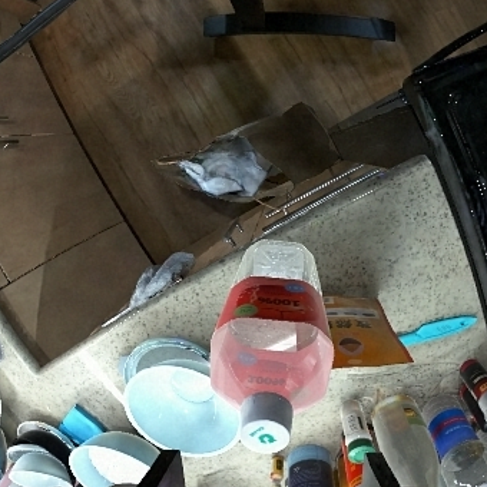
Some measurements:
(1) how far forward must the claw go to be level with the bottle at pixel column 255, row 334
[m]
Solution: 0.095
(2) Check whether the end effector's approach axis comes within 0.02m of the bottle at pixel column 255, row 334.
Solution: nope
(3) how far is the point at column 337, row 360 away from the gripper tips
[m]
Solution: 0.216
(4) what sideways move puts the gripper in line with the point at column 479, row 252? [m] Positive means right.
Solution: 0.266
(5) Estimate how much forward motion is left before the fingertips come level with the point at column 479, row 252. [m]
Solution: 0.280
